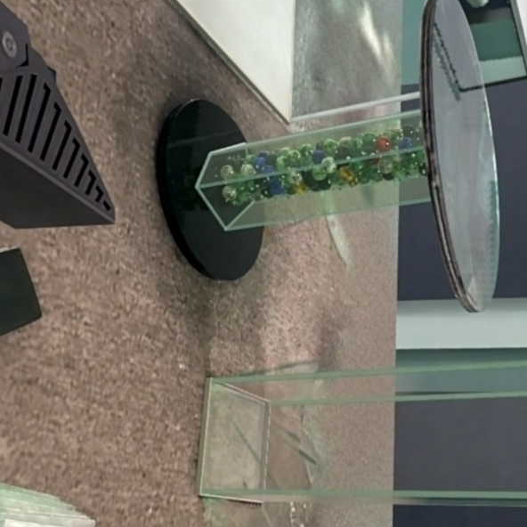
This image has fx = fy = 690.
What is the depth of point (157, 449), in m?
0.601
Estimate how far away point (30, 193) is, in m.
0.156
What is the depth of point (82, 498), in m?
0.516
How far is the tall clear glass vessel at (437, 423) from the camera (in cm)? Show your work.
True size ≈ 12.8 cm
Opposite edges: (435, 366), (442, 504)
Apparent size = √((442 - 435)² + (504 - 366)²) = 138 px
Distance from the camera = focal length · true size / apparent size = 690 · 12.8 / 138 = 64.0 cm
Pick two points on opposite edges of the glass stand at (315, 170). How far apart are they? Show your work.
True size ≈ 32.3 cm
Opposite edges: (158, 193), (493, 145)
Apparent size = √((493 - 158)² + (193 - 145)²) = 338 px
